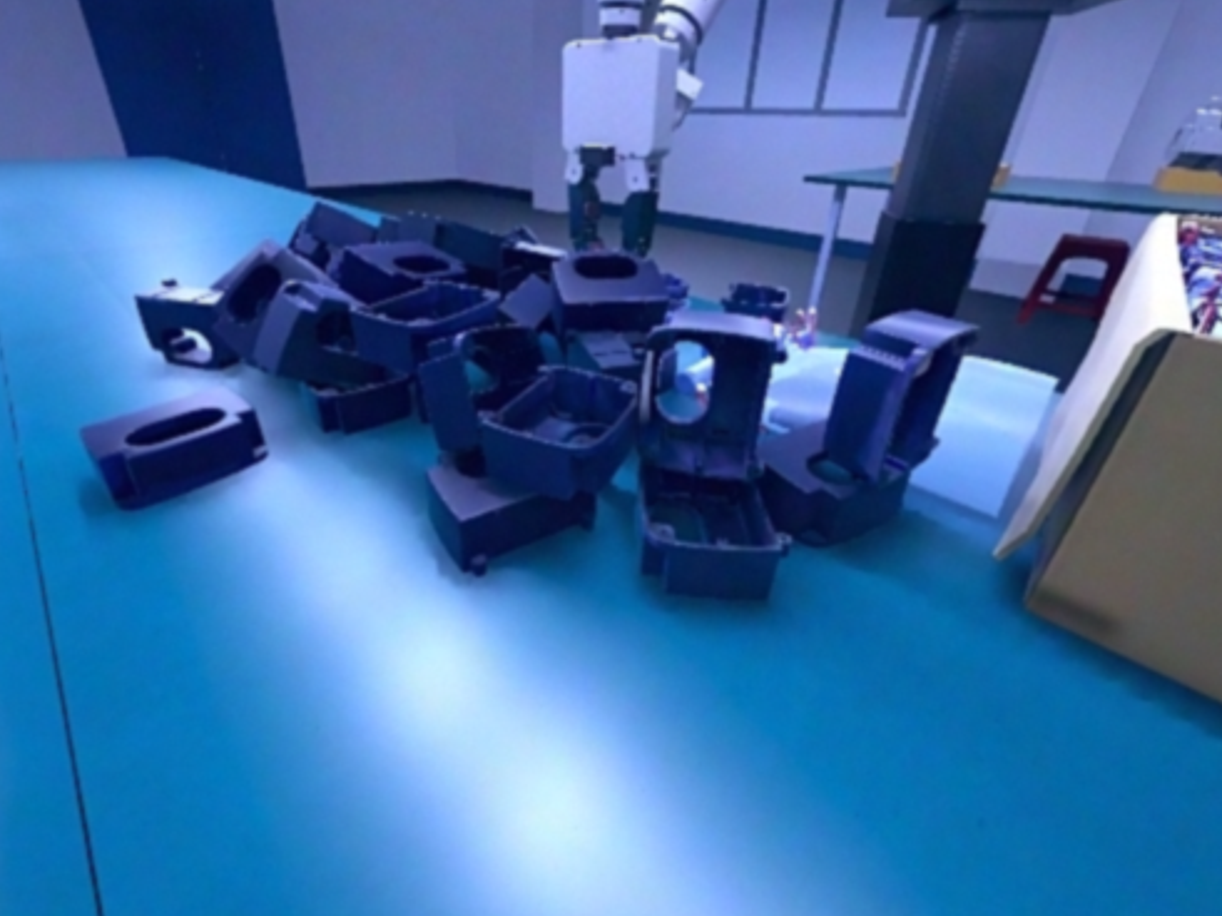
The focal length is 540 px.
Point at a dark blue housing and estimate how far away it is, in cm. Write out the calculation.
Pixel: (874, 436)
Edges: (862, 477), (926, 314)
Apparent size = √((926 - 862)² + (477 - 314)²) = 175 px
Actual size ≈ 8.3 cm
Distance from the camera = focal length · actual size / apparent size = 540 · 8.3 / 175 = 25.6 cm
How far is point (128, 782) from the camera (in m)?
0.169
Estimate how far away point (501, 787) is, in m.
0.171
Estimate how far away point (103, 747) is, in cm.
17.8
